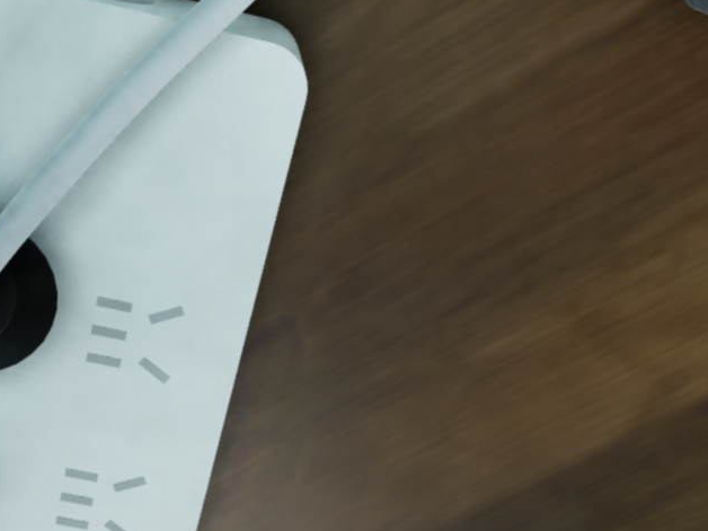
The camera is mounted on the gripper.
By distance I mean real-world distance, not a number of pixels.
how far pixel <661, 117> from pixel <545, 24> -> Around 3.3 centimeters
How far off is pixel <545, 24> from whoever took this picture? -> Around 22.4 centimeters
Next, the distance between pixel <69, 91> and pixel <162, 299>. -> Around 4.4 centimeters
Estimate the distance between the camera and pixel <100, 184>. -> Around 19.9 centimeters
